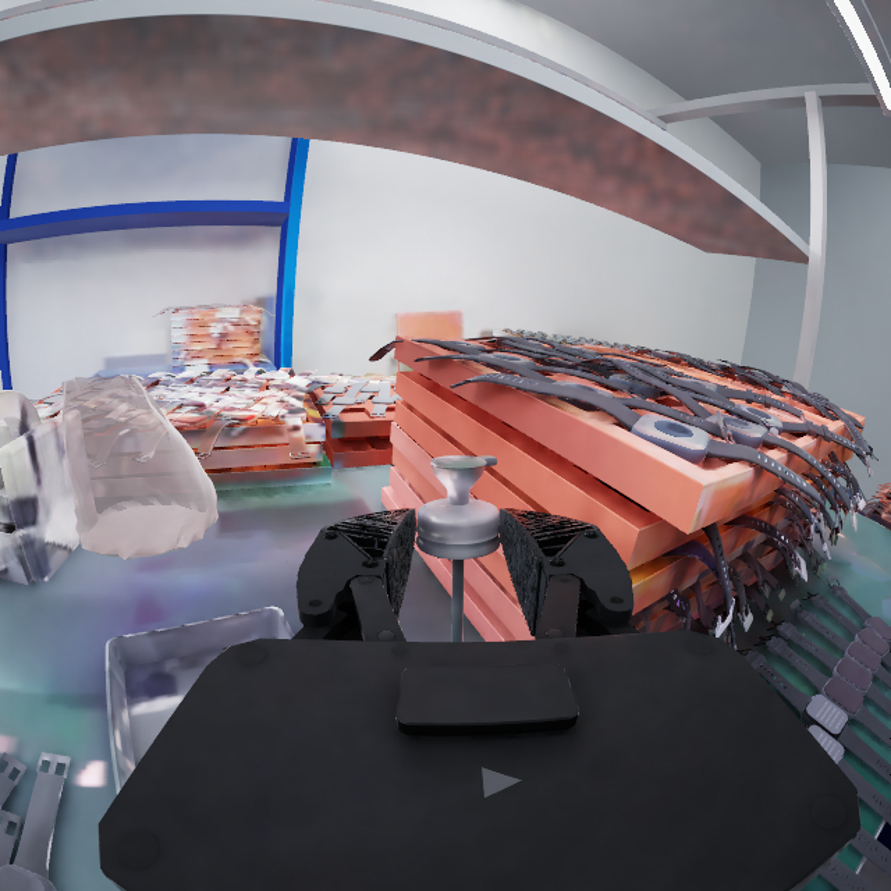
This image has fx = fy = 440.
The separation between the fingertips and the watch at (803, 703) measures 34.7 centimeters.
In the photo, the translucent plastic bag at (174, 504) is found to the left of the gripper.
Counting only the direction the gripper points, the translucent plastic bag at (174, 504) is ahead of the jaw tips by 18.2 centimeters.
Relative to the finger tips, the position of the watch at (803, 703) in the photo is lower.
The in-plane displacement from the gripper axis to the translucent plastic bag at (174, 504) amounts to 27.3 centimeters to the left and 6.2 centimeters down.
